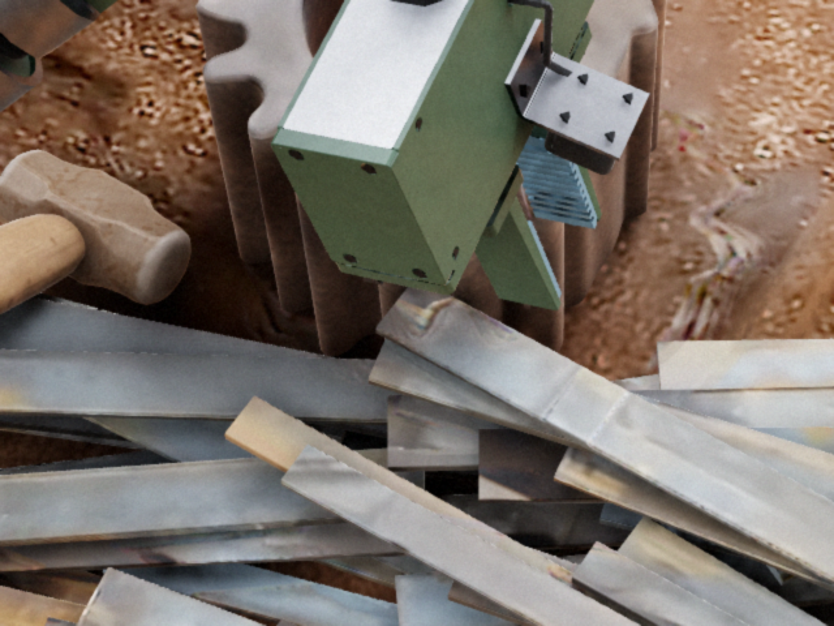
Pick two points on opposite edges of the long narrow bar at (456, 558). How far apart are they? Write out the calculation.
True size ≈ 2.1 cm
Endpoints: (447, 577), (471, 533)
Size in pixels = √((471 − 447)² + (577 − 533)²) = 50 px
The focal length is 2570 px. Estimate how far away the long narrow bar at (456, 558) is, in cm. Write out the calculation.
Depth = focal length × true size ÷ size in pixels = 2570 × 2.1 ÷ 50 = 107.9 cm
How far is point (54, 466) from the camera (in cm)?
110.7
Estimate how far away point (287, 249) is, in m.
1.106
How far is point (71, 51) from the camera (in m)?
1.236
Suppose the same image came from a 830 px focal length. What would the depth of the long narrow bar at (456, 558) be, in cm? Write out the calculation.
Depth = focal length × true size ÷ size in pixels = 830 × 2.1 ÷ 50 = 34.9 cm
